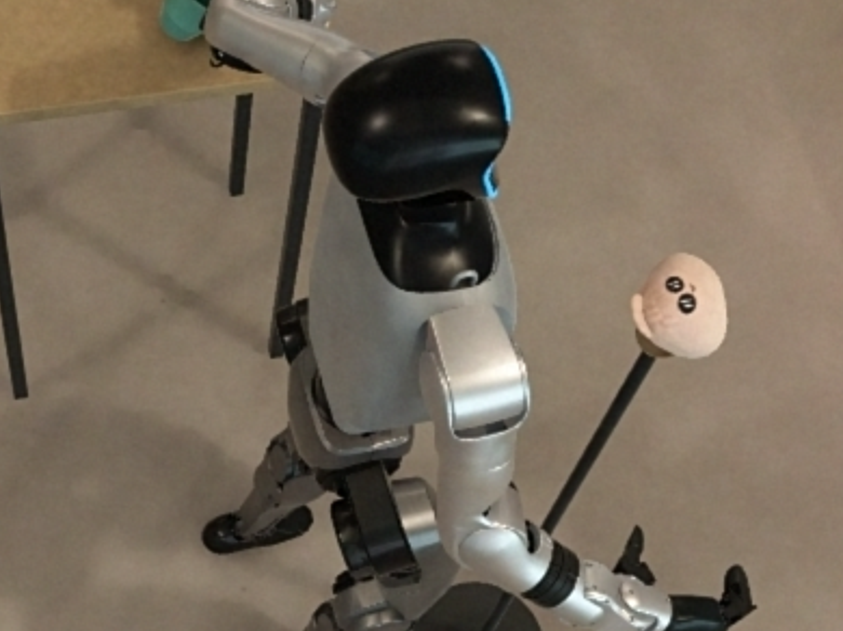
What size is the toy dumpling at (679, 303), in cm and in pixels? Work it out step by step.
True size: about 8.5 cm
Edges: (646, 278), (723, 336)
Size in pixels = sqrt((723 - 646)^2 + (336 - 278)^2) = 96 px
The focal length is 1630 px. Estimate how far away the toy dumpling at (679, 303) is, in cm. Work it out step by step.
Depth = focal length * true size / size in pixels = 1630 * 8.5 / 96 = 144.3 cm
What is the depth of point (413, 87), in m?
1.173
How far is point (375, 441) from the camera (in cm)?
164.8
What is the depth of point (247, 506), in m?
2.293
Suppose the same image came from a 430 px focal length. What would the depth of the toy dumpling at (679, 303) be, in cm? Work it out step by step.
Depth = focal length * true size / size in pixels = 430 * 8.5 / 96 = 38.1 cm
